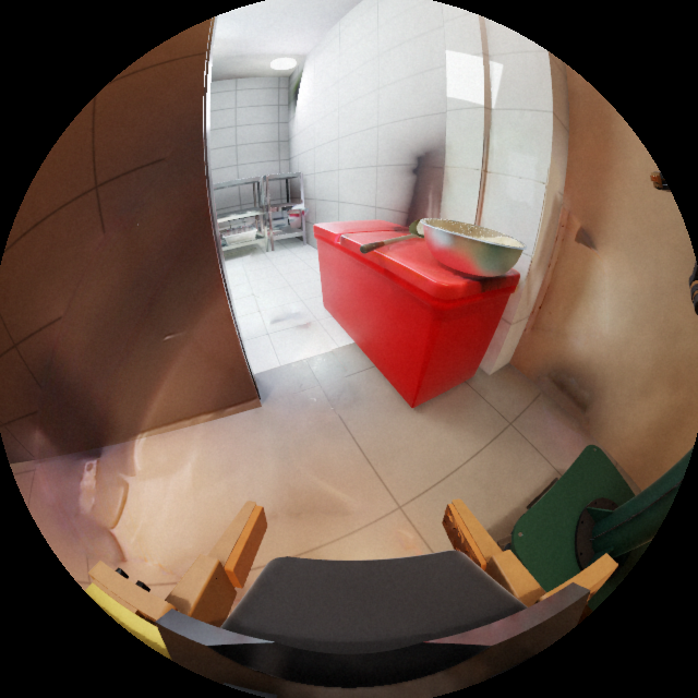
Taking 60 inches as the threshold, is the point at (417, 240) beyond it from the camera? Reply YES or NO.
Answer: NO.
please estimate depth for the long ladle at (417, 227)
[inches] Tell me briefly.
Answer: Maybe 41.3 inches.
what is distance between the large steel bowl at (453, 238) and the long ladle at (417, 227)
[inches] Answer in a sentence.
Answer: The distance is about 22.1 inches.
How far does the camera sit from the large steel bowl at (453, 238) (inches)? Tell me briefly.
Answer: Roughly 22.4 inches from the viewpoint.
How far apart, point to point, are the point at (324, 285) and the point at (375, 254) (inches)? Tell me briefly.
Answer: Estimated: 27.0 inches.
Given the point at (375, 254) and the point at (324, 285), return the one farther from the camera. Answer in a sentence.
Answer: The point at (324, 285) is further.
